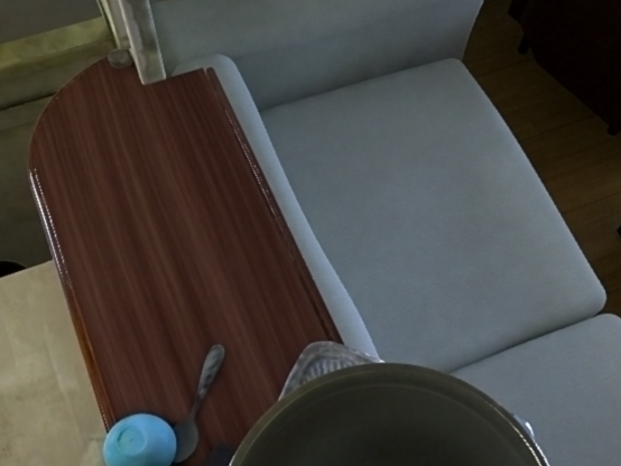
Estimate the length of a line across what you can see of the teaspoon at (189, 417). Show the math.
Physical size ≈ 13.3 cm
Endpoints: (176, 462), (212, 346)
Size in pixels = sqrt((212 - 176)^2 + (462 - 346)^2) = 121 px
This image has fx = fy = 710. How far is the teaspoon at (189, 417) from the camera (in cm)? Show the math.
Depth = focal length * physical size / size in pixels = 710 * 13.3 / 121 = 78.0 cm
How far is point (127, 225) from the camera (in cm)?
85.9
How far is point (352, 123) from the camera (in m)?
1.706
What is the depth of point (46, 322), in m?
0.971
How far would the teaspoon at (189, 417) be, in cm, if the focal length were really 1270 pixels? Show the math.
Depth = focal length * physical size / size in pixels = 1270 * 13.3 / 121 = 139.6 cm
